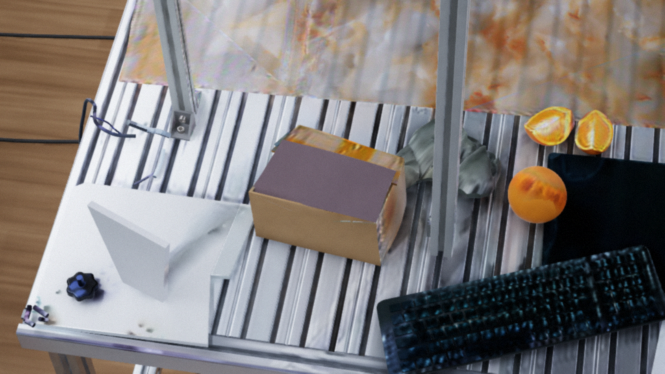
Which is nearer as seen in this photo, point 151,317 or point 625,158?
point 151,317

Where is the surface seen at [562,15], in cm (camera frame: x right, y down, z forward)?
(34.9, -26.1, 229.5)

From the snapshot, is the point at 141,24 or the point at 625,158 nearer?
the point at 625,158

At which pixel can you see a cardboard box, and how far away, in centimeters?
(356, 198), 196.3 centimeters

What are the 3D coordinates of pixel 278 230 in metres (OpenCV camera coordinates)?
(-0.073, 0.059, 2.049)

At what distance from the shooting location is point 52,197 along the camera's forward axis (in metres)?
3.05

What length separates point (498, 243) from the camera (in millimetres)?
2077

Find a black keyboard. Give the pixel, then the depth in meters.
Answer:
[560,307], 1.978 meters

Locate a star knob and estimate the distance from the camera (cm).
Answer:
[84,282], 201.6 cm

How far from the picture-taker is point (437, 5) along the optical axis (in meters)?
2.31

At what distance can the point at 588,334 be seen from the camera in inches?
77.18

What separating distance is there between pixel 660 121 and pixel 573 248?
260 millimetres

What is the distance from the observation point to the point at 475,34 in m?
2.28

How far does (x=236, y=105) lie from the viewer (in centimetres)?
221.5

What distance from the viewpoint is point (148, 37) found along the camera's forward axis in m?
2.29

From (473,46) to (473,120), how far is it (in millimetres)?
140

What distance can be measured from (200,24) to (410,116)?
364 millimetres

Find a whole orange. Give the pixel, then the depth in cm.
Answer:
[527, 201], 202.7 cm

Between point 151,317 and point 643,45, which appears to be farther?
point 643,45

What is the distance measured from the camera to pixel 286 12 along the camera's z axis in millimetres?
2316

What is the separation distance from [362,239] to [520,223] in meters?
0.23
